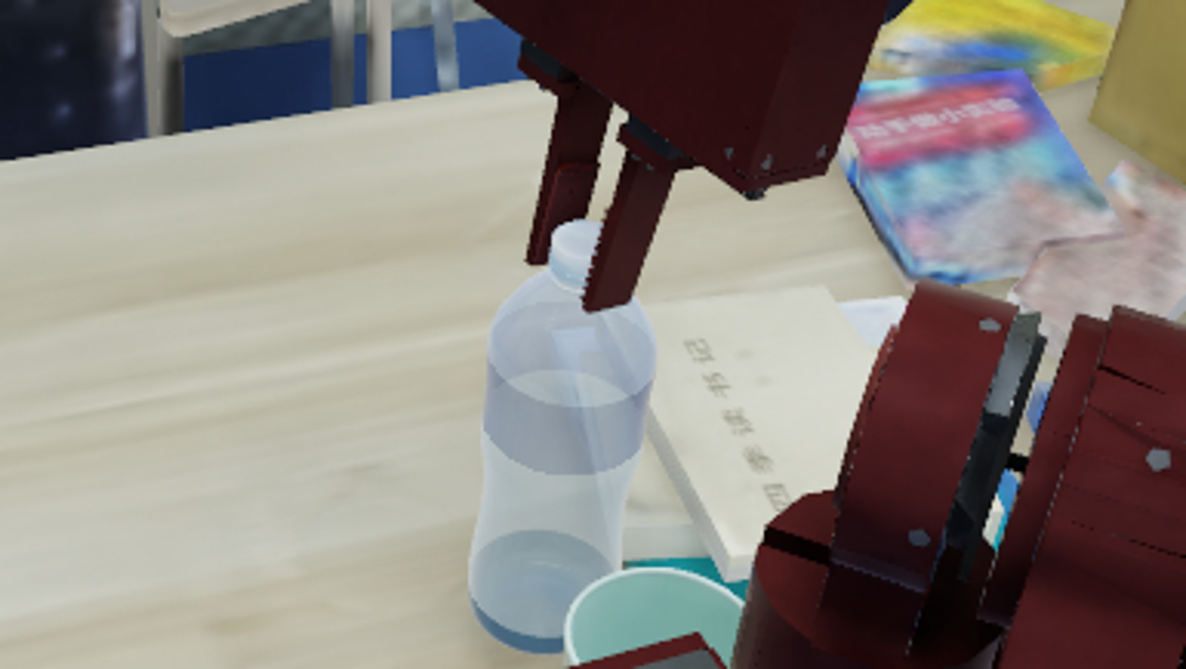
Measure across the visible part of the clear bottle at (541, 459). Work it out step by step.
True size ≈ 6.3 cm
Endpoints: (481, 449), (633, 475)
Apparent size = √((633 - 481)² + (475 - 449)²) = 154 px
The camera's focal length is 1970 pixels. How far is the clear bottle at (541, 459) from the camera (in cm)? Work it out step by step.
Depth = focal length × true size / apparent size = 1970 × 6.3 / 154 = 80.6 cm
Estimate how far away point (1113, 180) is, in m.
1.181
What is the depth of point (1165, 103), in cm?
120.7
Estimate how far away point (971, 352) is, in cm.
31.3
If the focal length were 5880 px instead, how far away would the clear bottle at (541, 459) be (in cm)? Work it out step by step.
Depth = focal length × true size / apparent size = 5880 × 6.3 / 154 = 240.5 cm
